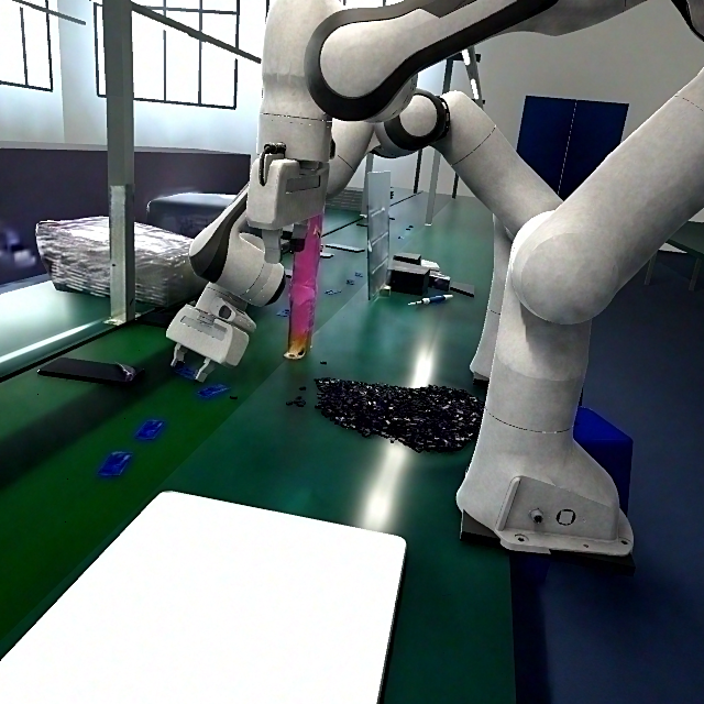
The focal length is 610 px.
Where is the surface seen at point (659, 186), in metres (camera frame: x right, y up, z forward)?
(0.309, 0.166, 0.609)

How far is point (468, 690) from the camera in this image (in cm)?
54.2

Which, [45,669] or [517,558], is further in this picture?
[517,558]

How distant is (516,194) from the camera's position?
1.139m

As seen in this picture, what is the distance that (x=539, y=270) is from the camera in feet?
1.971

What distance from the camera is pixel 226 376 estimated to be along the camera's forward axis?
1197 mm

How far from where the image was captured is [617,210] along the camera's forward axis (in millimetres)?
611

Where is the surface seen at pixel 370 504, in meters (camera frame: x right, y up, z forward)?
(0.024, -0.203, 0.810)

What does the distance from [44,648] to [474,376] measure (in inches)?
37.11

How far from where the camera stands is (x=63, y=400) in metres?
1.025

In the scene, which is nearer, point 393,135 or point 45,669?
point 45,669

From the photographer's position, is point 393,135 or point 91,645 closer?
point 91,645

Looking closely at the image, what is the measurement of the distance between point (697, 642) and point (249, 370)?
1360 mm

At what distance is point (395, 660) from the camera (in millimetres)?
565

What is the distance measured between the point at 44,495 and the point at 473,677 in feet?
1.816

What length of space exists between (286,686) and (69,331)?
1.044 metres

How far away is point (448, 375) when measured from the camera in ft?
4.313

